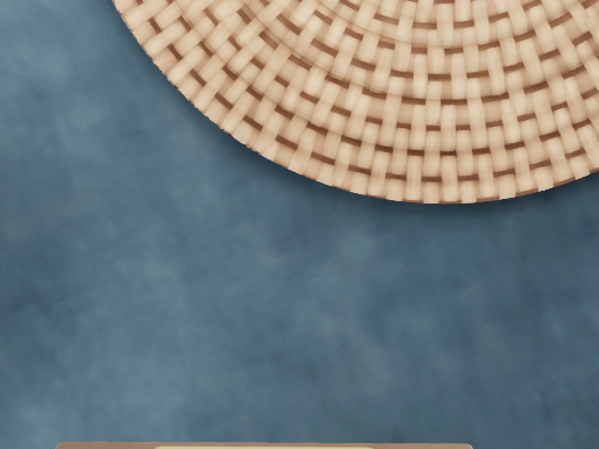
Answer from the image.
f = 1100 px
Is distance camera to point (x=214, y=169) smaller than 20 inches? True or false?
true
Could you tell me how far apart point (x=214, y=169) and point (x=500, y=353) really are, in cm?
7.6 centimetres
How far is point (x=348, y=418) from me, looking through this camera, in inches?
9.8 inches
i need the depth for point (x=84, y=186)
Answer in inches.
9.5 inches
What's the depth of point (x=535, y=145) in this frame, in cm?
23.5 centimetres
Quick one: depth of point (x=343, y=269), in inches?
9.6 inches
